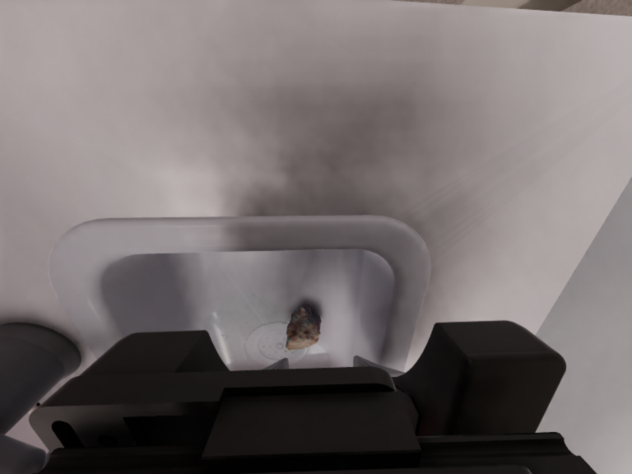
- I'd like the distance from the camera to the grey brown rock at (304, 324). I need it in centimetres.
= 16.9
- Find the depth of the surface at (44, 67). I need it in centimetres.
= 6.5
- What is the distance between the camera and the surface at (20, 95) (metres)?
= 0.067
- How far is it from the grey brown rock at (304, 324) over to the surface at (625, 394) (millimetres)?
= 297
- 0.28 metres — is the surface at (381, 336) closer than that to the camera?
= Yes.
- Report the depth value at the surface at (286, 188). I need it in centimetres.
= 8.5
